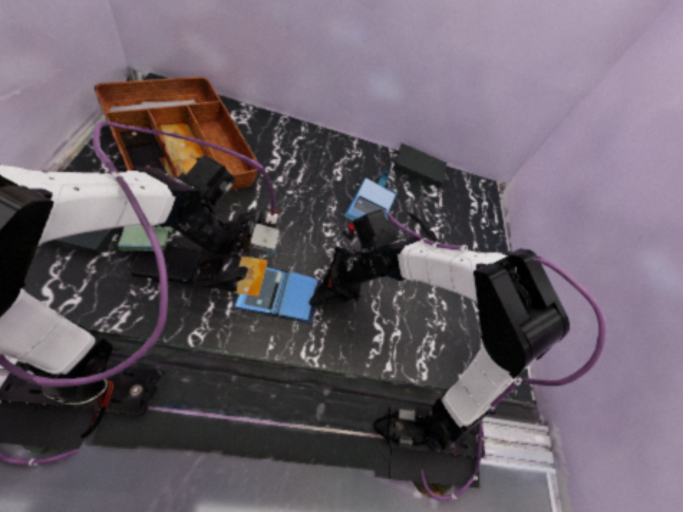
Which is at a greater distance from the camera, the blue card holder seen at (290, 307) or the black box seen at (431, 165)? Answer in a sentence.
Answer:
My answer is the black box.
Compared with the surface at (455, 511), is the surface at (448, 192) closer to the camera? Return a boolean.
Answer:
false
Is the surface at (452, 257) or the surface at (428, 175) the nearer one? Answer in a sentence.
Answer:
That's the surface at (452, 257).
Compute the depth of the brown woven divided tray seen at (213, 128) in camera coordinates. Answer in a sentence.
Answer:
The depth is 970 millimeters.
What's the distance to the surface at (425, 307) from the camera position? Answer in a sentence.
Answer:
The surface at (425, 307) sits about 840 millimeters away.
